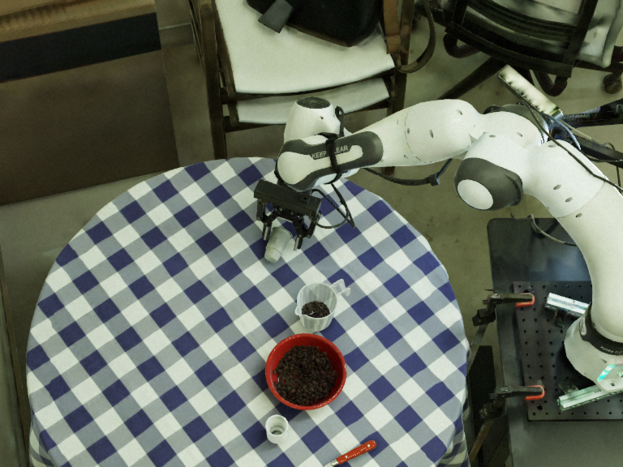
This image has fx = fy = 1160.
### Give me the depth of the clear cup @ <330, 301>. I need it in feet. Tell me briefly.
Approximately 7.9 feet.

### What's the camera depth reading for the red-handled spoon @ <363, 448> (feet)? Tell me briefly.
Approximately 7.6 feet.

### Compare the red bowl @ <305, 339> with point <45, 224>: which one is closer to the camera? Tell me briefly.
The red bowl @ <305, 339>, it seems.

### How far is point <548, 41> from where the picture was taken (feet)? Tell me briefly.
10.1 feet, roughly.

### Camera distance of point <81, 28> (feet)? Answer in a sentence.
Point <81, 28> sits about 9.2 feet away.

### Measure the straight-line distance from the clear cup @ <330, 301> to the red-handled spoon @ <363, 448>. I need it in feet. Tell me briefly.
Roughly 1.0 feet.

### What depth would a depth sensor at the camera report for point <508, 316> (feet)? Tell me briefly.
7.9 feet from the camera.

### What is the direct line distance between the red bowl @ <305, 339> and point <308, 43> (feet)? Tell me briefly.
About 3.1 feet apart.

